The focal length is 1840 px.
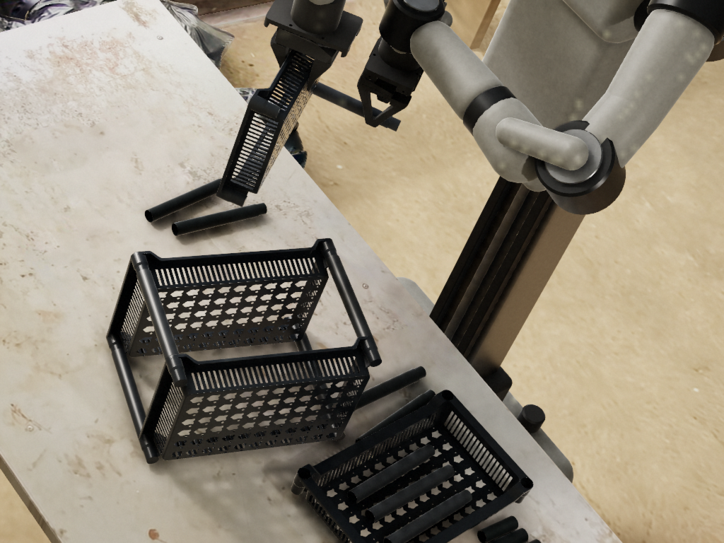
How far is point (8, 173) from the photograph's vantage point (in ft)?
7.791

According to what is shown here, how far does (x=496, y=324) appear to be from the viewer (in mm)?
2738

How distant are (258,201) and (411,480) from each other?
1.524 ft

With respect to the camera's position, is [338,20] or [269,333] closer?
[338,20]

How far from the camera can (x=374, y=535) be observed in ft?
7.120

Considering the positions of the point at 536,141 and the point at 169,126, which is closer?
the point at 536,141

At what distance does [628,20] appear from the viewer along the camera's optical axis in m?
2.127

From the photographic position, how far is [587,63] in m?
2.222

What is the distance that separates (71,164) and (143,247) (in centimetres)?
16.1

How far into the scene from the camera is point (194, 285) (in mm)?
2143

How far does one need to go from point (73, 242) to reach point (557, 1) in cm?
67.7

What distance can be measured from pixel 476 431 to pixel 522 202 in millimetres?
432

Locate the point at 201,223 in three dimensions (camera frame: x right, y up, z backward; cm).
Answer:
(-20.9, 6.3, -239.4)

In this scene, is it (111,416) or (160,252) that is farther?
(160,252)

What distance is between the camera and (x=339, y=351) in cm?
212.9

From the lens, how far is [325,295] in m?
2.399

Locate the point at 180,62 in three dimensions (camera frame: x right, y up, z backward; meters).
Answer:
(-0.257, 0.296, -2.609)
